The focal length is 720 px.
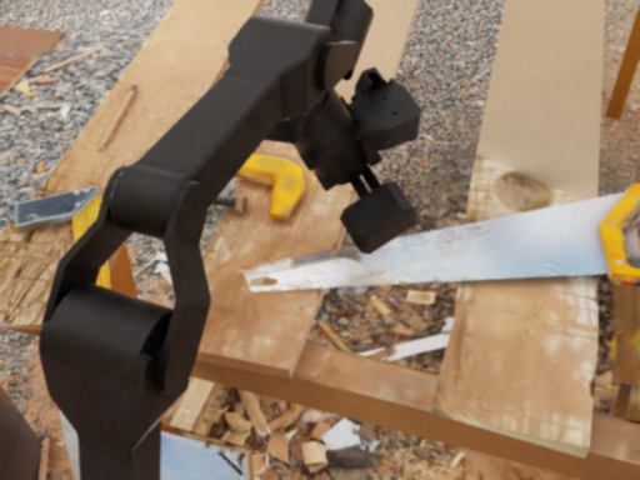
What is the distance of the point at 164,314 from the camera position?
398 millimetres

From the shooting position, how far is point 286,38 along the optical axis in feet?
1.685

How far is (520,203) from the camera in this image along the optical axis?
94.2 cm

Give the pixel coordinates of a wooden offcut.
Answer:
[313, 459]

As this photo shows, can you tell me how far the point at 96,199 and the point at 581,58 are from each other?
30.09 inches

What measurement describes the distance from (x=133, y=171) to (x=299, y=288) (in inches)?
18.61

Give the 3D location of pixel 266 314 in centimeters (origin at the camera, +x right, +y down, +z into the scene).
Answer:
(-6.2, 8.7, 84.2)

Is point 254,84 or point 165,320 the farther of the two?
point 254,84

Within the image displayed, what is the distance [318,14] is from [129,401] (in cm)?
35.4

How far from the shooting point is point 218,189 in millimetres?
444

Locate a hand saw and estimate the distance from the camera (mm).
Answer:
(610,231), 863 mm

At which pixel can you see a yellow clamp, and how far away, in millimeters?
(278, 175), 972 millimeters

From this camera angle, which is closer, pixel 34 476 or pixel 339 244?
pixel 339 244

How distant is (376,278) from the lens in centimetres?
86.2

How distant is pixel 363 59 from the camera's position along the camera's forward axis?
1161 millimetres

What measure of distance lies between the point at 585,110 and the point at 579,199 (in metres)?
0.181

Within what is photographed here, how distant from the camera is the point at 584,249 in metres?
0.862

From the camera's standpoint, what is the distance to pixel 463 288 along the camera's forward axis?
0.853 meters

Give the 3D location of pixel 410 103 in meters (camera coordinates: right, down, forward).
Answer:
(0.083, -0.125, 0.656)

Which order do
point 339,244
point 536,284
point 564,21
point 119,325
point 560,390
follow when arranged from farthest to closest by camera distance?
1. point 564,21
2. point 339,244
3. point 536,284
4. point 560,390
5. point 119,325
